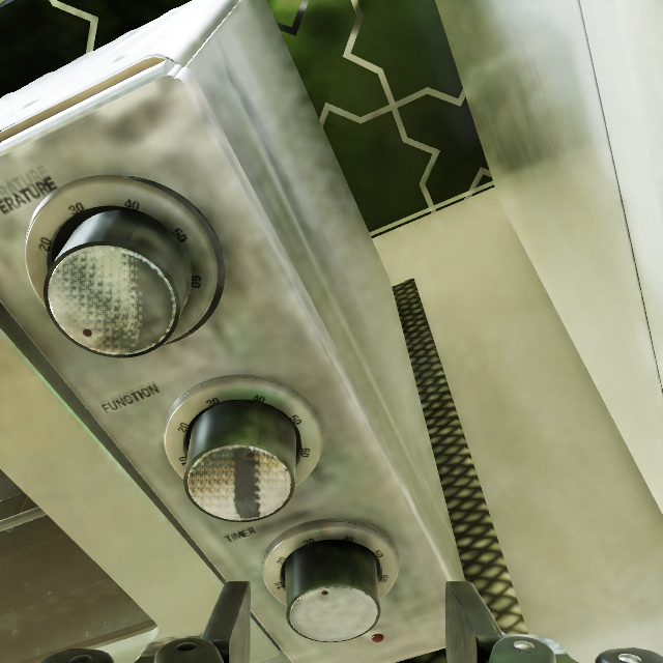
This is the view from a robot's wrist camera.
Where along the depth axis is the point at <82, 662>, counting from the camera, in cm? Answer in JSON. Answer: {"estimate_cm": 12.4}
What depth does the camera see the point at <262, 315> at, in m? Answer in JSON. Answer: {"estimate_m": 0.170}
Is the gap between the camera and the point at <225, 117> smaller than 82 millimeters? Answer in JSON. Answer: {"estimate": false}
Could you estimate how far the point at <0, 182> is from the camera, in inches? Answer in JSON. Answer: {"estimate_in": 5.9}
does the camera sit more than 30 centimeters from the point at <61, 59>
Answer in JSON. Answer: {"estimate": true}
